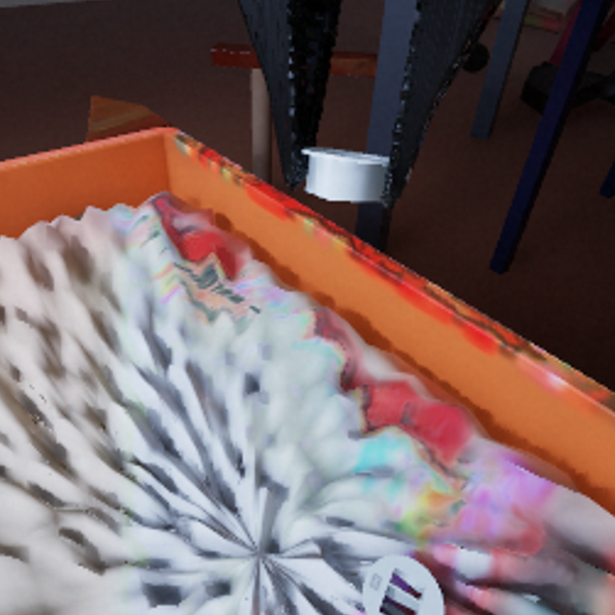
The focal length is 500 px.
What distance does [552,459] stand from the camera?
0.296 metres

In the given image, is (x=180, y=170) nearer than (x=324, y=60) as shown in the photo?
No

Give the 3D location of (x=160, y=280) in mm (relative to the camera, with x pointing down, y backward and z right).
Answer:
(-22, -365, -109)

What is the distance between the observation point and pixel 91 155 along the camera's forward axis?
435 millimetres

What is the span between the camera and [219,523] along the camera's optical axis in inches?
9.51

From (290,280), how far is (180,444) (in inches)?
7.14

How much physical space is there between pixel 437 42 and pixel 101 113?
65.6cm

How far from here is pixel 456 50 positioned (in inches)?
4.77

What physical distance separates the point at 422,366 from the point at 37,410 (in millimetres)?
237

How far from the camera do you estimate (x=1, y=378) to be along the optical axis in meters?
0.293

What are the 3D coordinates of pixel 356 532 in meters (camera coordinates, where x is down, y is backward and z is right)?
(0.100, -0.239, 0.022)

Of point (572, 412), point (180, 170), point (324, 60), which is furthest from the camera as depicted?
point (180, 170)

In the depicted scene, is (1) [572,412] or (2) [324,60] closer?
(2) [324,60]

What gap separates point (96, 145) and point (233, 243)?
0.542ft

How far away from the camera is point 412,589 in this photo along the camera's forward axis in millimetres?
225

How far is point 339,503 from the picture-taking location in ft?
0.814

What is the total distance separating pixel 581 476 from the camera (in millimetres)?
287

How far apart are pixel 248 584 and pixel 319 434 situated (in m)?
0.079

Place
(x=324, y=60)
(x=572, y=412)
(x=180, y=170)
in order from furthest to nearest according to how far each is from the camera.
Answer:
(x=180, y=170) > (x=572, y=412) > (x=324, y=60)

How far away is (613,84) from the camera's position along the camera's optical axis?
4.284ft

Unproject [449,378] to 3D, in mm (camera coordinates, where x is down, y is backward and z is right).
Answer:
(43, -328, 90)

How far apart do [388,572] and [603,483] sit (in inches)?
5.36
